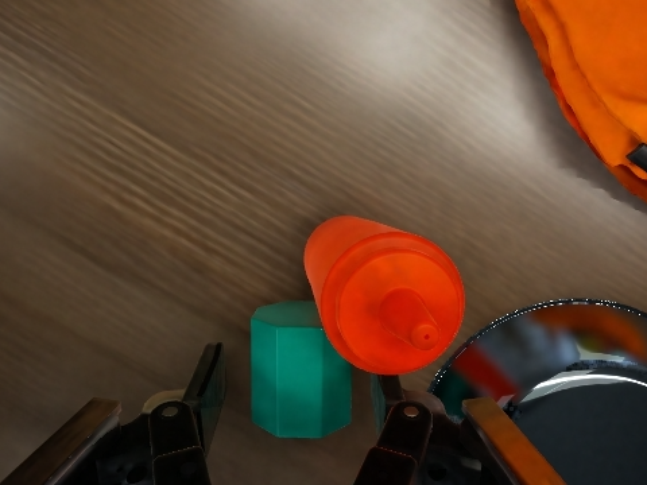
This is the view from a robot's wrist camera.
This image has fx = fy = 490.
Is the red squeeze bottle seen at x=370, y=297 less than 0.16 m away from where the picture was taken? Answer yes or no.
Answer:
Yes
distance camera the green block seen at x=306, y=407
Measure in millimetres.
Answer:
168 mm
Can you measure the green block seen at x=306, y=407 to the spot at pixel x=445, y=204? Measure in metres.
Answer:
0.096 m
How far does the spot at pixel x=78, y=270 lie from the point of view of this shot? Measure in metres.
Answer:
0.200 m
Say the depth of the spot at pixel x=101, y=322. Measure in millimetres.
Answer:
203 mm
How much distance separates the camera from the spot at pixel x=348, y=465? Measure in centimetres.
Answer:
21.2 cm
